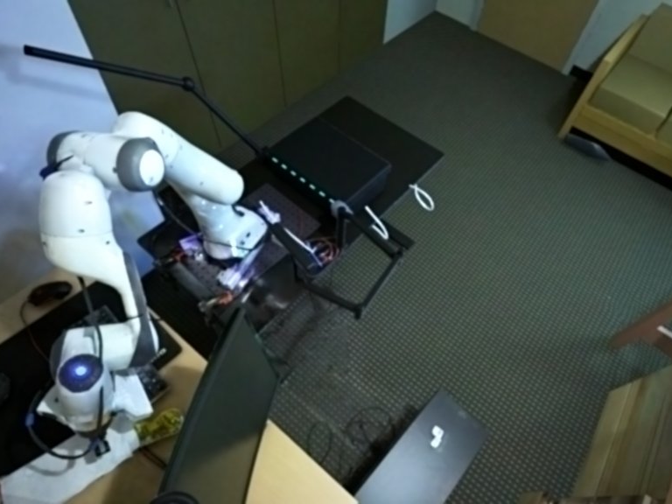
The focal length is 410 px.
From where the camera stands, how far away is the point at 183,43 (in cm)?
216.7

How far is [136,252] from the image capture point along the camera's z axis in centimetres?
217.9

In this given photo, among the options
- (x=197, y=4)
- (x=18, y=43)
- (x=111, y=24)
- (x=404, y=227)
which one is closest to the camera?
(x=18, y=43)

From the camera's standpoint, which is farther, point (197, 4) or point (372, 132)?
point (197, 4)

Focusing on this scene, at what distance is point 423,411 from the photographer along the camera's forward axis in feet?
4.925

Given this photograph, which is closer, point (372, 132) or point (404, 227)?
point (372, 132)

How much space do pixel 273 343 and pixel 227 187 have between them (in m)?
1.185

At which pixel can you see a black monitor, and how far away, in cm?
(221,420), 80.1 cm

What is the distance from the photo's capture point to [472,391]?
197.7 centimetres

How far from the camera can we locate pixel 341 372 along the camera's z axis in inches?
80.17

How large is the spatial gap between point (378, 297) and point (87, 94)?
1560 millimetres

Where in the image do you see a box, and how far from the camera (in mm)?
[324,204], 1589 mm

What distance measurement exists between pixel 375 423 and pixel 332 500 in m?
0.861

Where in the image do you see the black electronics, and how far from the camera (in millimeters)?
(344, 171), 1566 millimeters

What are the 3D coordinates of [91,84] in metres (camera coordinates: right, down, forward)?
(-0.868, -0.600, 1.553)

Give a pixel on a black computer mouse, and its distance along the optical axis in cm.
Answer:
[37, 293], 137.2 cm

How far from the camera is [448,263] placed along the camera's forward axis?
237.5 cm

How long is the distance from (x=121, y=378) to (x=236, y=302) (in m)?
0.488

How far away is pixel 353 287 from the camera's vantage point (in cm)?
229.1

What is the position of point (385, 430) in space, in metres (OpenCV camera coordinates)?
(0.238, 0.840, 1.887)

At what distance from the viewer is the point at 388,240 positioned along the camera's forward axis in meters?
2.464
